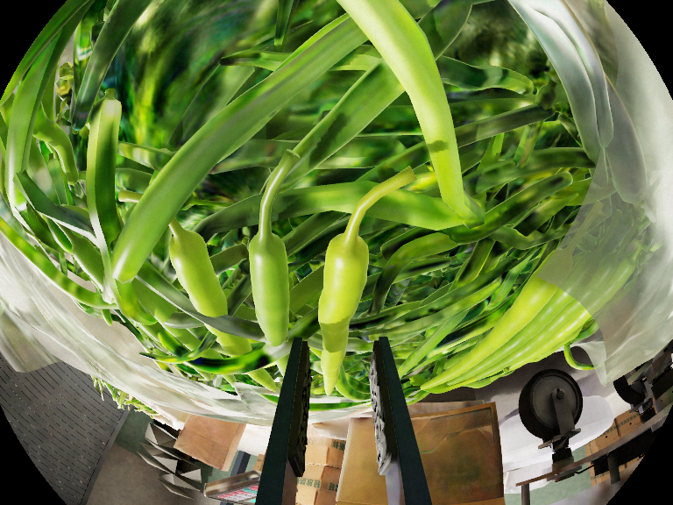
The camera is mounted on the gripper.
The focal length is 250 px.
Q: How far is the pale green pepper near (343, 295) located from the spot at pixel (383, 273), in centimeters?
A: ~4.0cm
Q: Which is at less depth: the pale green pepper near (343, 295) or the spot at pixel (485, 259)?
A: The pale green pepper near (343, 295)
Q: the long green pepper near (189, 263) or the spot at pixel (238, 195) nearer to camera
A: The long green pepper near (189, 263)
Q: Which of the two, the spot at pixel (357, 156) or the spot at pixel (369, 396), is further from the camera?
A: The spot at pixel (369, 396)
